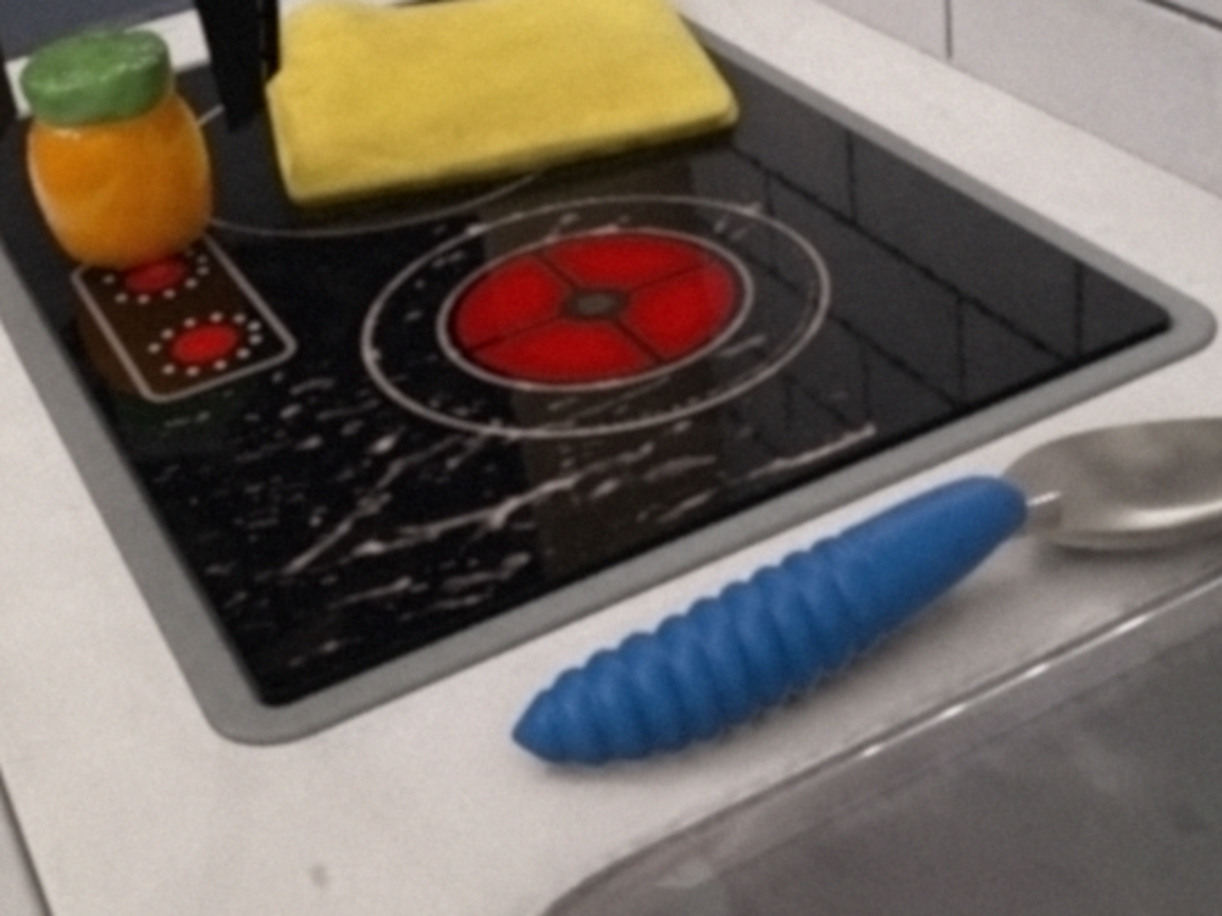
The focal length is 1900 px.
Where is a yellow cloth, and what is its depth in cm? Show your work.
Position in the image: (363, 79)
Endpoints: (270, 110), (694, 41)
Span in the image = sqrt((694 - 270)^2 + (110 - 41)^2) = 430 px
True span: about 11.0 cm
Depth = focal length * true span / span in the image = 1900 * 11.0 / 430 = 48.6 cm
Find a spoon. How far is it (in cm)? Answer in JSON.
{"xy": [757, 622], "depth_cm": 27.7}
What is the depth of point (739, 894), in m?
0.259
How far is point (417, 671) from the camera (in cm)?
30.2
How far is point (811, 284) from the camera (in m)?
0.388
